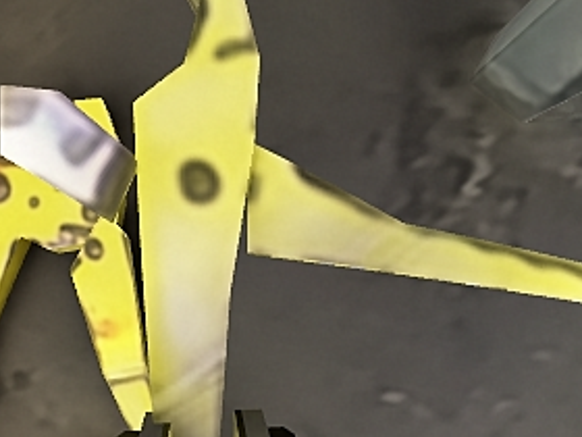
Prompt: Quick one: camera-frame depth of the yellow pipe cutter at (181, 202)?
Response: 14.5 centimetres.

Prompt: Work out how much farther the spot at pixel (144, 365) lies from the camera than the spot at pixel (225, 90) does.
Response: 14.9 centimetres.

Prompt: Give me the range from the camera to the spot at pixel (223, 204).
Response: 14.6 centimetres.

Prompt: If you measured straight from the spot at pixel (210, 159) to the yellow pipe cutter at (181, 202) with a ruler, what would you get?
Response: 1.2 centimetres.

